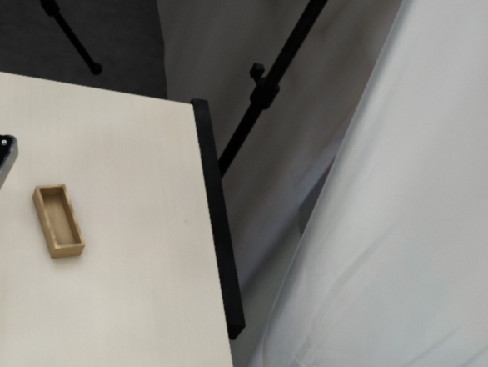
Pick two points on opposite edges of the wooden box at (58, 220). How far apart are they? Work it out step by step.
Actual span ≈ 5.5 cm
Opposite edges: (40, 226), (75, 215)
Span in pixels = √((75 - 40)² + (226 - 215)²) = 37 px
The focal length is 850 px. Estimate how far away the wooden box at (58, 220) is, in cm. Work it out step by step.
Distance from the camera = focal length · actual span / span in pixels = 850 · 5.5 / 37 = 126.4 cm
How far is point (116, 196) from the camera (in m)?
1.381
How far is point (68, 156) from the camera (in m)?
1.398
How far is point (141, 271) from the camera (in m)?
1.308
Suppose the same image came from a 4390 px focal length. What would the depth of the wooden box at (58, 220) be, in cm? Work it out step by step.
Distance from the camera = focal length · actual span / span in pixels = 4390 · 5.5 / 37 = 652.6 cm
